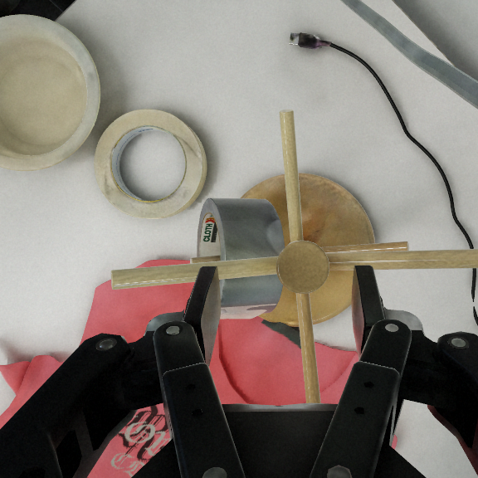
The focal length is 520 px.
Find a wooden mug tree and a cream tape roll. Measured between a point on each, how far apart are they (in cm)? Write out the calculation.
Wooden mug tree: at (319, 274), depth ≈ 22.1 cm
Cream tape roll: at (131, 207), depth ≈ 54.8 cm
Offset in the image plane ≈ 19.1 cm
Depth offset = 54.8 − 22.1 = 32.7 cm
Total distance = √(offset in the image plane² + depth offset²) = √(19.1² + 32.7²) = 37.9 cm
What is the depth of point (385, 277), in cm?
57.1
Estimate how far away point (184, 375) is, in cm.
13.1
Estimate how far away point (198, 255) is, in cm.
48.6
